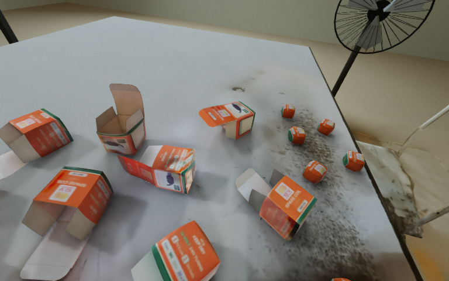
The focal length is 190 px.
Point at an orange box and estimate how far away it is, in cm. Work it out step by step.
Pixel: (173, 169)
Edge pixels: (119, 161), (195, 171)
Apparent span = √((195 − 119)² + (171 − 161)²) = 77 px
Real span ≈ 11.2 cm
Depth = focal length × real span ÷ apparent span = 190 × 11.2 ÷ 77 = 27.6 cm
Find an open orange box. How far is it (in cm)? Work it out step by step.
Pixel: (43, 138)
Edge pixels: (15, 118), (36, 159)
Apparent span = √((36 − 15)² + (159 − 118)²) = 46 px
Real span ≈ 6.9 cm
Depth = focal length × real span ÷ apparent span = 190 × 6.9 ÷ 46 = 28.5 cm
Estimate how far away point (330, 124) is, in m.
0.41
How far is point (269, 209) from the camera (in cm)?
24.6
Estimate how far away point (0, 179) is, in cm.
27.4
